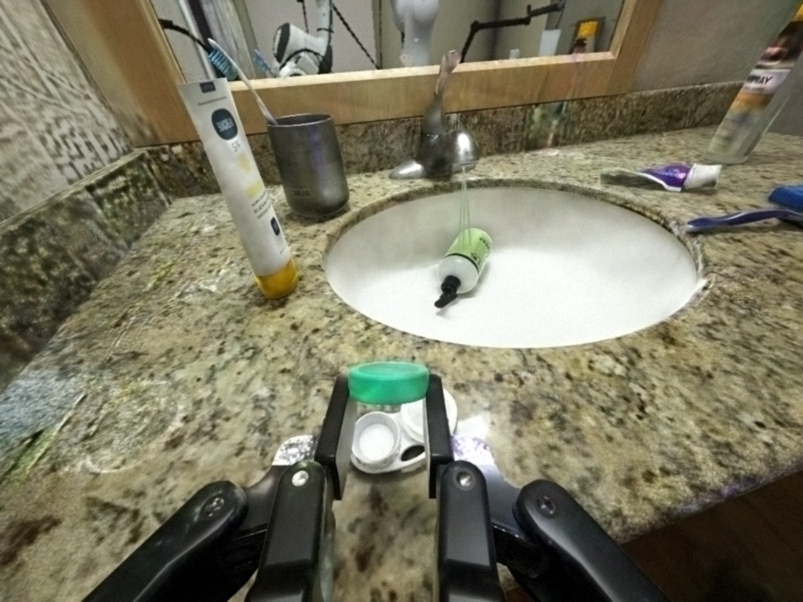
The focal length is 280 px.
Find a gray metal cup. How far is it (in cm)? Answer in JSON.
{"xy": [313, 186], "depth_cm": 35.0}
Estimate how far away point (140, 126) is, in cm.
40.5
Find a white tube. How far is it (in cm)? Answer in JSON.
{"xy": [244, 194], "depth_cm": 20.3}
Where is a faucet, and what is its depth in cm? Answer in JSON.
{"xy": [433, 126], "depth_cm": 44.3}
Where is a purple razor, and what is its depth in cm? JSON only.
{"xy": [779, 213], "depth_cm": 29.5}
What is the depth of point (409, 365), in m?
0.115
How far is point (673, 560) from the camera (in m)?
0.724
